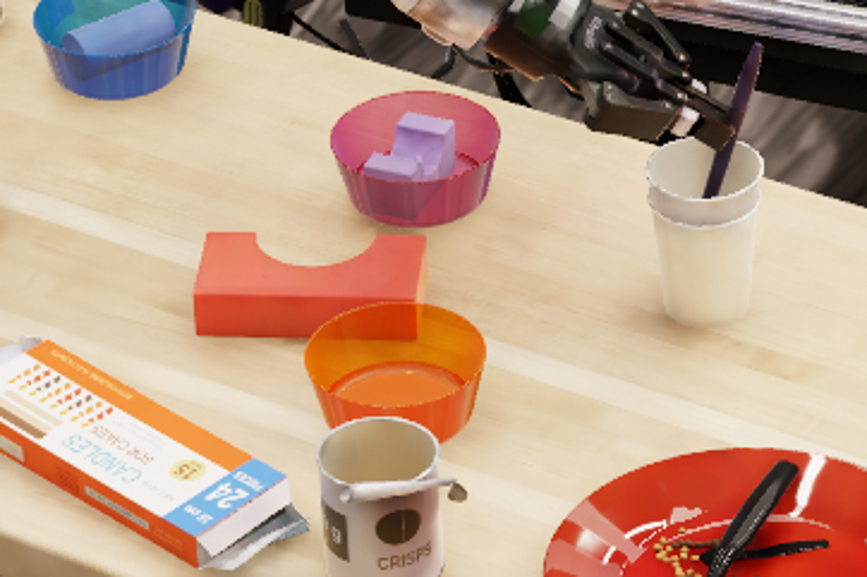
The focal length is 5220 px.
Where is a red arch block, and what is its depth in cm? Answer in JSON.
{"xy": [223, 298], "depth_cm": 349.5}
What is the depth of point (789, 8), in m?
3.972
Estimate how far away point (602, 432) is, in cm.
339.2
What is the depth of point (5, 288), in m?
3.576
